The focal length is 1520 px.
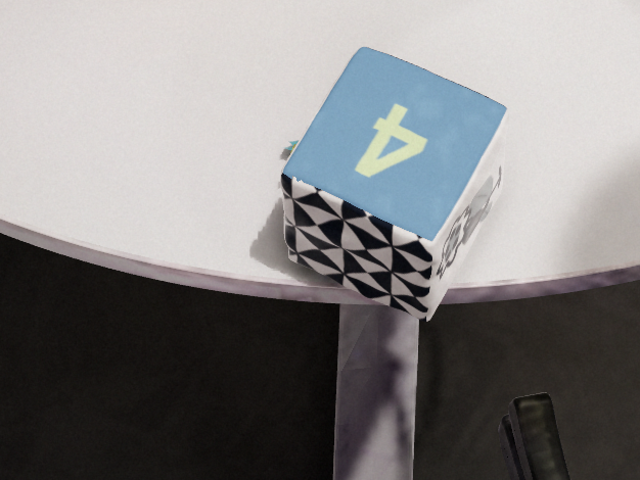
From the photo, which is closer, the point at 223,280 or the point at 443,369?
the point at 223,280

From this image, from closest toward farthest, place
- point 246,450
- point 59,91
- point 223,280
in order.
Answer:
point 223,280
point 59,91
point 246,450

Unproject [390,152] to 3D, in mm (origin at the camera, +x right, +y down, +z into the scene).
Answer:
(30, -37, 642)

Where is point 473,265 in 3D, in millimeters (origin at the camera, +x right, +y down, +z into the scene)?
(72, 12, 707)

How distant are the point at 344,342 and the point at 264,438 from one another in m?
0.119

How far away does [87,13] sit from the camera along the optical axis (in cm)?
77.8

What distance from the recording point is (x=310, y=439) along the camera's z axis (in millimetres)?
1448

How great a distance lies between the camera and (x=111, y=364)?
149.0cm

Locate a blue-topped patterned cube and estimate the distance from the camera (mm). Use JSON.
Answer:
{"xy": [399, 124], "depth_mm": 648}

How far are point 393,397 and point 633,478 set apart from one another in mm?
237

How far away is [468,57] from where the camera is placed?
2.492 feet

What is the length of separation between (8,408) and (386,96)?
908mm

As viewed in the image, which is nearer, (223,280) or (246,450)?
(223,280)

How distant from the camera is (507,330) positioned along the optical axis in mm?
1497

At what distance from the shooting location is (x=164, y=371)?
148.5cm

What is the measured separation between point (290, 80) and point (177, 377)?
0.766 metres

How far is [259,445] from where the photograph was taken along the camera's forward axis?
144.6 cm

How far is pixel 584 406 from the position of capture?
1456 millimetres
